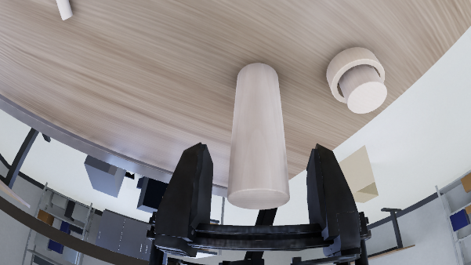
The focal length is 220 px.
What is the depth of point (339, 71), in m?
0.14
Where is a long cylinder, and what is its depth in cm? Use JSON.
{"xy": [250, 181], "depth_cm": 9.0}
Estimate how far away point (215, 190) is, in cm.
30.0
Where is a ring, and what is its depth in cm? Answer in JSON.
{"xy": [362, 58], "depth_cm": 12.9}
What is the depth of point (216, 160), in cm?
24.4
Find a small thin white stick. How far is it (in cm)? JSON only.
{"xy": [64, 0], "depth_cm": 9.7}
